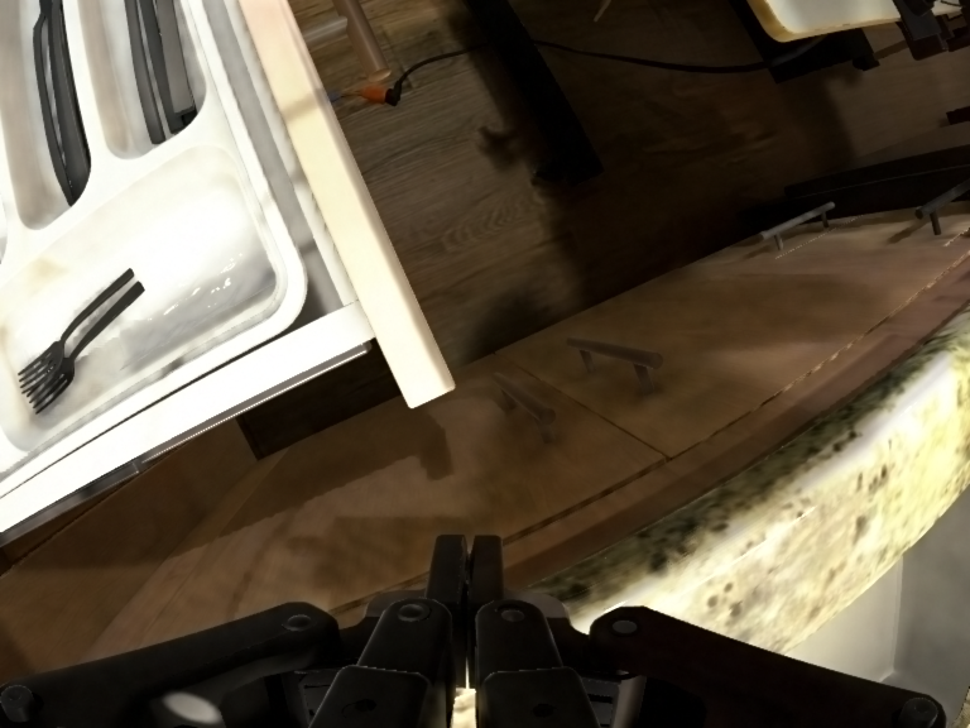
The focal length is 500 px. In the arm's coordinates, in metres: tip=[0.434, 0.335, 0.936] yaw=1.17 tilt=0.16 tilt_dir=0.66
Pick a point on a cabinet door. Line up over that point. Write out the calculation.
Cabinet door: pixel (678, 358)
Going straight down, the gripper lands at: (420, 336)
Offset right in the picture: about 0.218 m
Offset up in the picture: about 0.019 m, after correcting for the viewing angle (in raw pixels, the point is below the landing spot)
Picture right, in the arm's axes = (cos(yaw), sin(yaw)) = (cos(1.17), sin(1.17)) = (0.390, 0.921)
Picture up, in the arm's axes = (-sin(yaw), cos(yaw)) = (-0.921, 0.390)
Move = offset right * picture right + offset up * picture up = 0.218 * (0.390, 0.921) + 0.019 * (-0.921, 0.390) = (0.068, 0.208) m
Goal = tip + move = (0.434, 0.335) + (0.068, 0.208) = (0.502, 0.543) m
Distance to move = sqrt(0.068^2 + 0.208^2) = 0.219 m
Lined up before the move (within 0.02 m)? 0.219 >= 0.02, so no
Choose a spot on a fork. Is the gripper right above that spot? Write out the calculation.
Fork: pixel (134, 295)
Going straight down, the gripper lands at: (420, 336)
Offset right in the picture: about -0.162 m
Offset up in the picture: about 0.077 m
Picture right, in the arm's axes = (cos(yaw), sin(yaw)) = (cos(1.17), sin(1.17)) = (0.390, 0.921)
Picture up, in the arm's axes = (-sin(yaw), cos(yaw)) = (-0.921, 0.390)
Move = offset right * picture right + offset up * picture up = -0.162 * (0.390, 0.921) + 0.077 * (-0.921, 0.390) = (-0.134, -0.119) m
Goal = tip + move = (0.434, 0.335) + (-0.134, -0.119) = (0.300, 0.216) m
Distance to move = sqrt((-0.134)^2 + (-0.119)^2) = 0.179 m
Lined up (within 0.02 m)? 0.179 >= 0.02, so no
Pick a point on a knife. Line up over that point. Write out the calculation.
Knife: pixel (178, 78)
Going straight down, the gripper lands at: (420, 336)
Offset right in the picture: about -0.140 m
Offset up in the picture: about 0.189 m
Picture right, in the arm's axes = (cos(yaw), sin(yaw)) = (cos(1.17), sin(1.17)) = (0.390, 0.921)
Picture up, in the arm's axes = (-sin(yaw), cos(yaw)) = (-0.921, 0.390)
Move = offset right * picture right + offset up * picture up = -0.140 * (0.390, 0.921) + 0.189 * (-0.921, 0.390) = (-0.229, -0.055) m
Goal = tip + move = (0.434, 0.335) + (-0.229, -0.055) = (0.205, 0.280) m
Distance to move = sqrt((-0.229)^2 + (-0.055)^2) = 0.236 m
Lined up before the move (within 0.02 m)? 0.236 >= 0.02, so no
